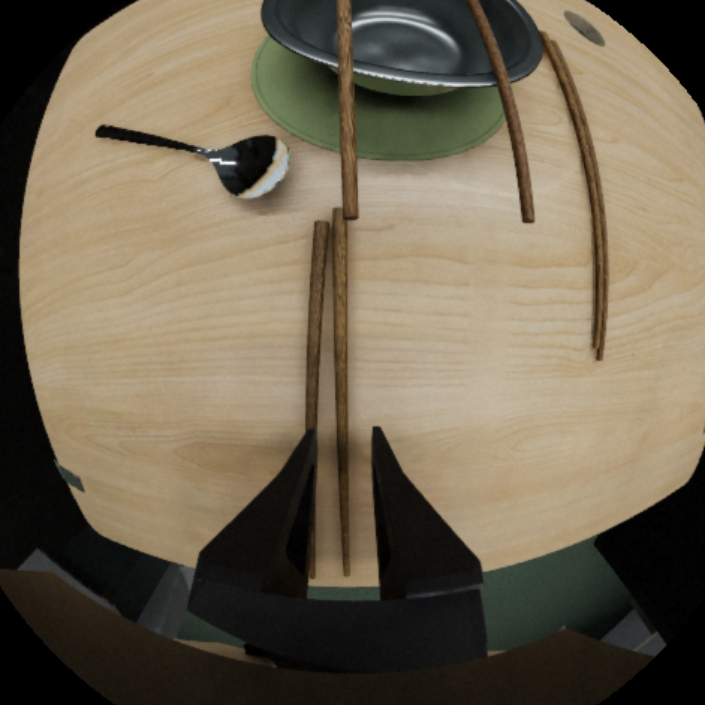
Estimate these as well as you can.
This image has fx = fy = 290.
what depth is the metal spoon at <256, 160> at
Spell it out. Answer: five inches
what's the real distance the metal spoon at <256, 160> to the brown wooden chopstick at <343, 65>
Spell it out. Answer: three inches
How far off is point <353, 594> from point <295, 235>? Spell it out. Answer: sixty-one inches
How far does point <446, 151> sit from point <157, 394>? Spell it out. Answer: nine inches
